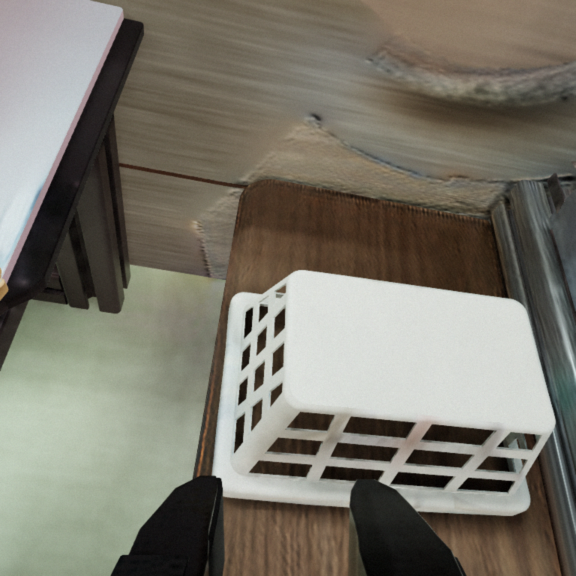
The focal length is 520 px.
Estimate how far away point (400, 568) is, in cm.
9.5
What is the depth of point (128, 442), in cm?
35.3
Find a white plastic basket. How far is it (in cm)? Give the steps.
Pixel: (471, 362)
Edges: (222, 379), (553, 411)
Apparent size = sqrt((553 - 222)**2 + (411 - 379)**2) = 333 px
Real size ~ 14.0 cm
Depth = focal length * real size / apparent size = 520 * 14.0 / 333 = 21.9 cm
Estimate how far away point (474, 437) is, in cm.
26.2
